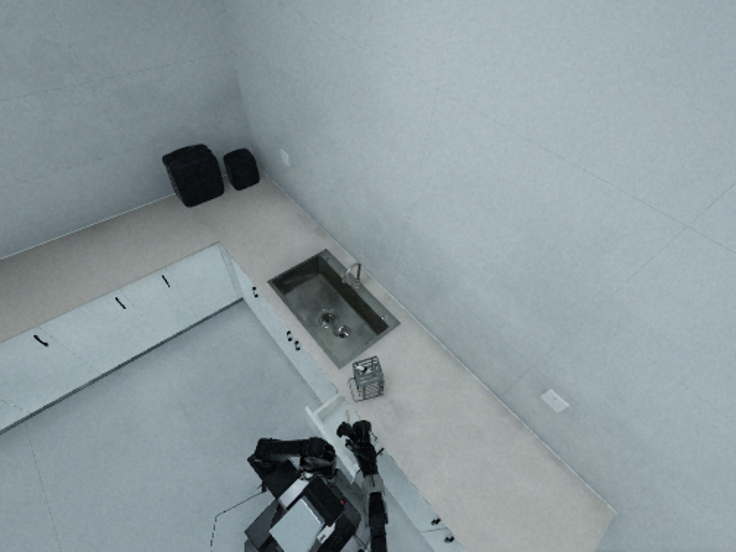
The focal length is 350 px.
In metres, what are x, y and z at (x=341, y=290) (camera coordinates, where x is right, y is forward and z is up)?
(-0.170, 2.250, -0.094)

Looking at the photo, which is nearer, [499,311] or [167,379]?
[499,311]

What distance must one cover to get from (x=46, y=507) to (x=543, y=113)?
3075mm

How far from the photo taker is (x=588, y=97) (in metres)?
0.849

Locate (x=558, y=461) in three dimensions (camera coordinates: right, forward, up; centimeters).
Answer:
(86.7, 160.1, -84.7)

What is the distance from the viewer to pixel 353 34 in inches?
52.27

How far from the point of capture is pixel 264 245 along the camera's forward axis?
7.427ft

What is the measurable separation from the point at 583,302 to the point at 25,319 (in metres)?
2.579

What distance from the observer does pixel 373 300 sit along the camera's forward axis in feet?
6.768

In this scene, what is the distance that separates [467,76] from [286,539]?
4.914ft

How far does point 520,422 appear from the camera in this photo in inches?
66.82

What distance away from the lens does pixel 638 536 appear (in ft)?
4.791

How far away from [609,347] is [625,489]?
0.703 meters

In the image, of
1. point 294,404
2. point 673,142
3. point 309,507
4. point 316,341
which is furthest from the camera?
point 294,404

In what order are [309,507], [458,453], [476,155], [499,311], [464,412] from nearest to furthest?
[309,507] < [476,155] < [499,311] < [458,453] < [464,412]

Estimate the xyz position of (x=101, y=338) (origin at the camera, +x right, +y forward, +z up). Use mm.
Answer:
(-1653, 2163, -390)

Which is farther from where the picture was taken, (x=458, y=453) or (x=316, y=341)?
(x=316, y=341)

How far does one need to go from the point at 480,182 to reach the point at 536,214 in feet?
0.713

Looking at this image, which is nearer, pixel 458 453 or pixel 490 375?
pixel 458 453

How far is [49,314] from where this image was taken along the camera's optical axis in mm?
1850

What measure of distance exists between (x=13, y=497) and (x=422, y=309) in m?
2.571

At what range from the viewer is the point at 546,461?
1597 mm

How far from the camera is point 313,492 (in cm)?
102.8
